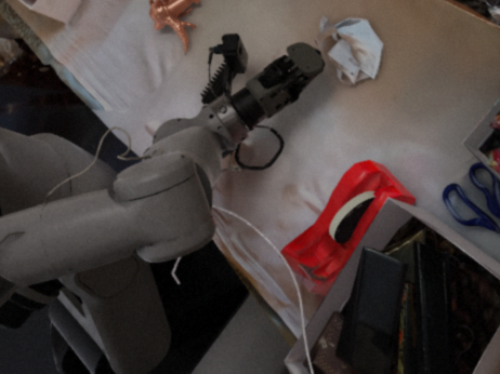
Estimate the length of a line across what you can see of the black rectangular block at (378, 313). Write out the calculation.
Real size ≈ 7.5 cm
Endpoints: (347, 306), (399, 318)
Size in pixels = sqrt((399 - 347)^2 + (318 - 306)^2) = 53 px
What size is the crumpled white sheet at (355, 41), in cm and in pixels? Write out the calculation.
Real size ≈ 7.9 cm
Endpoints: (329, 59), (373, 30)
Size in pixels = sqrt((373 - 329)^2 + (59 - 30)^2) = 53 px
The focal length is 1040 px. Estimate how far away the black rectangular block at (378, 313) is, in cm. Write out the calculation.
Depth = focal length * real size / size in pixels = 1040 * 7.5 / 53 = 147.2 cm
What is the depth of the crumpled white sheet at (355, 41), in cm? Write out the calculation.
Depth = focal length * real size / size in pixels = 1040 * 7.9 / 53 = 155.0 cm
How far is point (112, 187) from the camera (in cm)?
175.4
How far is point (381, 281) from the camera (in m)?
1.401
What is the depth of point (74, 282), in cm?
175.2
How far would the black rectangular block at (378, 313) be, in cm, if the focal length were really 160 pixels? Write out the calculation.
Depth = focal length * real size / size in pixels = 160 * 7.5 / 53 = 22.6 cm
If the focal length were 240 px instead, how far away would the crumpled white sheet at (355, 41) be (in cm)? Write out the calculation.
Depth = focal length * real size / size in pixels = 240 * 7.9 / 53 = 35.8 cm
